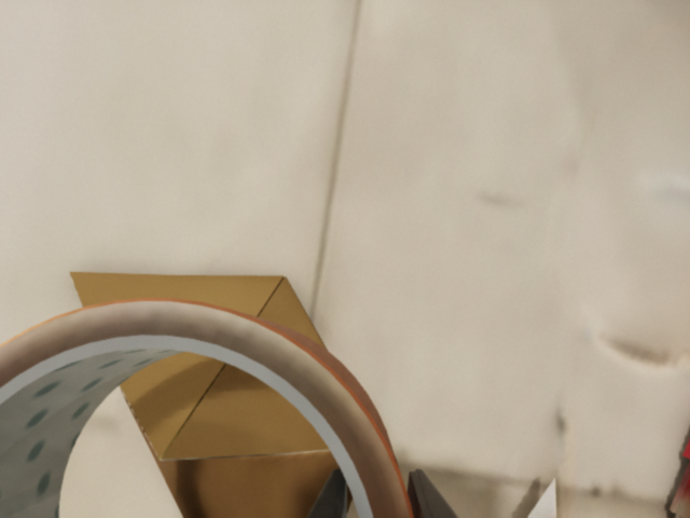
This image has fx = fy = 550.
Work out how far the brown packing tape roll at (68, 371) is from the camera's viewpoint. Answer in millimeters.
111 millimetres.
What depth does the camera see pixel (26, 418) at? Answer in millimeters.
118 millimetres.
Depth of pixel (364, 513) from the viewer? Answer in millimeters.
98 millimetres.
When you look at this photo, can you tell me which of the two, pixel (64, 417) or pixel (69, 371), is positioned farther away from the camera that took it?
Pixel (64, 417).
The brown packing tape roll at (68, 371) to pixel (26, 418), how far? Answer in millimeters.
18 millimetres.
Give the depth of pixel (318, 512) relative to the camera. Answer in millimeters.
90 millimetres.
